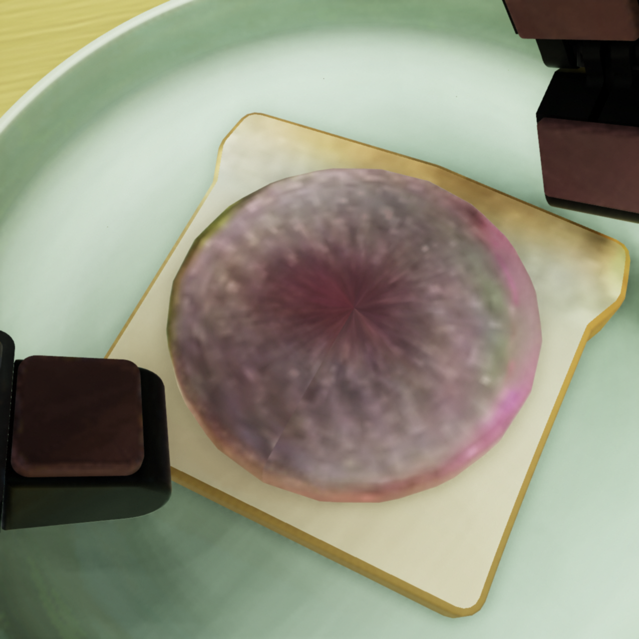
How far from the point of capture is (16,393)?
0.115 m

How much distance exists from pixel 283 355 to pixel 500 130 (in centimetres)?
10.1

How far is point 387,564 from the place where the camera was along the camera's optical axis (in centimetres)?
14.2

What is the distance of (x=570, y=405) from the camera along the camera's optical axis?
17.1 cm

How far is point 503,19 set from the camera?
0.196 metres

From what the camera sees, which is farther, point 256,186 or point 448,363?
point 256,186

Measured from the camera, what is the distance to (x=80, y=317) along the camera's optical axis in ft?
0.610

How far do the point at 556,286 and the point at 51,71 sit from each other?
138mm

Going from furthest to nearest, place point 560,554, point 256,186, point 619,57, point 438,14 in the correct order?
point 438,14
point 256,186
point 560,554
point 619,57

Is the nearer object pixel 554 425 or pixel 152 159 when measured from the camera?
pixel 554 425

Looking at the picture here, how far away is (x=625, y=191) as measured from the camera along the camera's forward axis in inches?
5.61

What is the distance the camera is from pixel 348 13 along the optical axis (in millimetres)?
205

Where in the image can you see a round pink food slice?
(440, 333)

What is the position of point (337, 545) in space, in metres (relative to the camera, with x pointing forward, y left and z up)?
(0.144, -0.004, -0.047)

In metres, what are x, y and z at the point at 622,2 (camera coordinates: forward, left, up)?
(0.113, -0.049, 0.052)

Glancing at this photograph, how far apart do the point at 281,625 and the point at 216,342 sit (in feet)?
0.211

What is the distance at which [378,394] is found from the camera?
0.485ft

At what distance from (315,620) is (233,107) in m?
0.144
